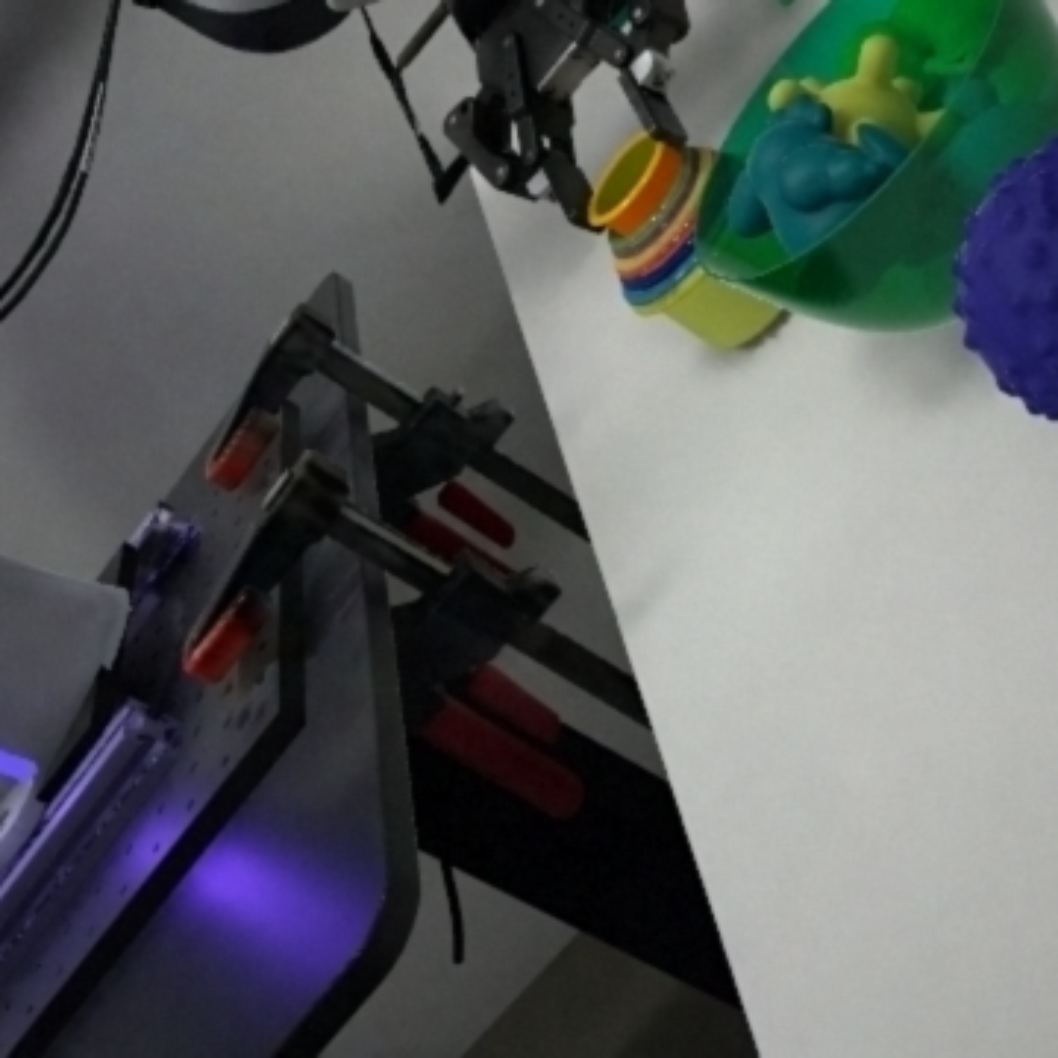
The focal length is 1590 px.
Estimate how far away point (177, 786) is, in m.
0.666
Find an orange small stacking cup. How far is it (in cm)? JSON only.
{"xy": [645, 154], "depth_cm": 71.6}
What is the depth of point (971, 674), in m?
0.484
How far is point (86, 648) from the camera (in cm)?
74.0
